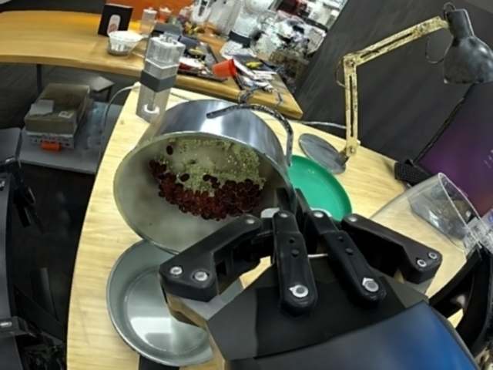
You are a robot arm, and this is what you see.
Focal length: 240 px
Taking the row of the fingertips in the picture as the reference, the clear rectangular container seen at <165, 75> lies above it.
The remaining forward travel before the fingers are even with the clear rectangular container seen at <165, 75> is 0.246 m.
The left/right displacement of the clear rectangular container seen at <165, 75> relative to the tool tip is 0.160 m to the left.
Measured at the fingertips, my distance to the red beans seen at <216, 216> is 0.070 m.
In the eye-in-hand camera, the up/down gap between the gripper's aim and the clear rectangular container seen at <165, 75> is 0.106 m up.
